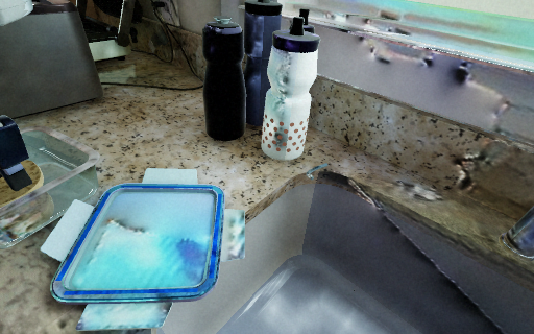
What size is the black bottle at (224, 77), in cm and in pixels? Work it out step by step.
True size ≈ 19.1 cm
Opposite edges: (224, 34), (224, 140)
Size in the image = 140 − 34 = 106 px
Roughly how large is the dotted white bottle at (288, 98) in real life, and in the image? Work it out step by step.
True size ≈ 18.6 cm
Opposite edges: (281, 159), (294, 52)
Size in the image = √((294 − 281)² + (159 − 52)²) = 108 px
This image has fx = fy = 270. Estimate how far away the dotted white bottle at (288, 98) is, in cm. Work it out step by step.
Distance = focal length × true size ÷ size in the image = 270 × 18.6 ÷ 108 = 46.5 cm
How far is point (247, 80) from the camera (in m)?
0.544
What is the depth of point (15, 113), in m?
0.531
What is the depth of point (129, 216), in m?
0.372
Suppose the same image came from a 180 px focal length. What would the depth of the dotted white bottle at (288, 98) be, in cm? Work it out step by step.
Distance = focal length × true size ÷ size in the image = 180 × 18.6 ÷ 108 = 31.0 cm
